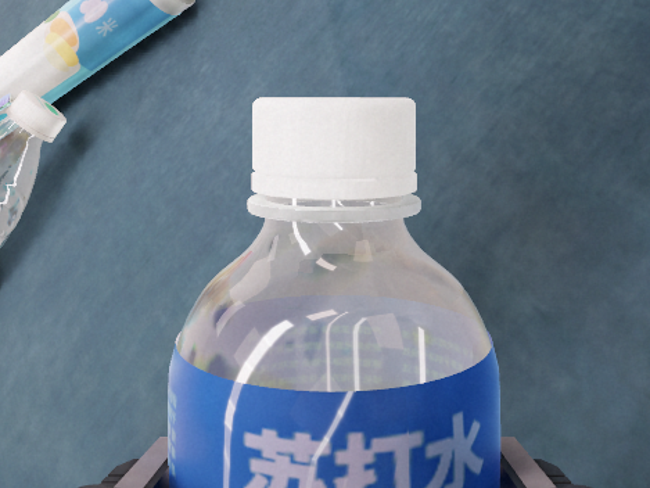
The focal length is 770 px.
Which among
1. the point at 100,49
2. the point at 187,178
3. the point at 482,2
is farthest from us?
the point at 100,49

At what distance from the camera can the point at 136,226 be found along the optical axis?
43.9 centimetres

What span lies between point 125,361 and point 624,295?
25.2 cm

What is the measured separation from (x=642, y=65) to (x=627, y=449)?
0.14 m

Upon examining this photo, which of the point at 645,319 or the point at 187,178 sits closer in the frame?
the point at 645,319

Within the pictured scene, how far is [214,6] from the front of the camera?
478 millimetres

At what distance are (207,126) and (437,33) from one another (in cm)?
14.6

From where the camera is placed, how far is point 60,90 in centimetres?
52.7

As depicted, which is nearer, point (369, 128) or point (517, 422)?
point (369, 128)

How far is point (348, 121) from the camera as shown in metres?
0.13

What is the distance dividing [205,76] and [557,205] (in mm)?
245

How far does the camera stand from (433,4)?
36.4cm

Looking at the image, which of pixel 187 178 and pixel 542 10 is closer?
pixel 542 10

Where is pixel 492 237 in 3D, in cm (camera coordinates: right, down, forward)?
(6.5, -0.2, 29.8)

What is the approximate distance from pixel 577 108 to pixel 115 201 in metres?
0.28

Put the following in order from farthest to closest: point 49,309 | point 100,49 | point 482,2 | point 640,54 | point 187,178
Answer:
point 100,49 → point 49,309 → point 187,178 → point 482,2 → point 640,54

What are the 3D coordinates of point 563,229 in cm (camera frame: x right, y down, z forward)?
(8.7, -0.5, 28.1)

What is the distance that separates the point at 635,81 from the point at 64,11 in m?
0.36

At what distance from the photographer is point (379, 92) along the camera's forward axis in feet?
1.19

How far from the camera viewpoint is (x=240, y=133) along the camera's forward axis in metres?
0.41

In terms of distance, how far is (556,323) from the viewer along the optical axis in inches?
10.60

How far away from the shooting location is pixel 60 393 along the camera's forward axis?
0.42 m

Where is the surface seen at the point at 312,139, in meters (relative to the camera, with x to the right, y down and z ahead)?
(-0.002, -0.017, 0.127)
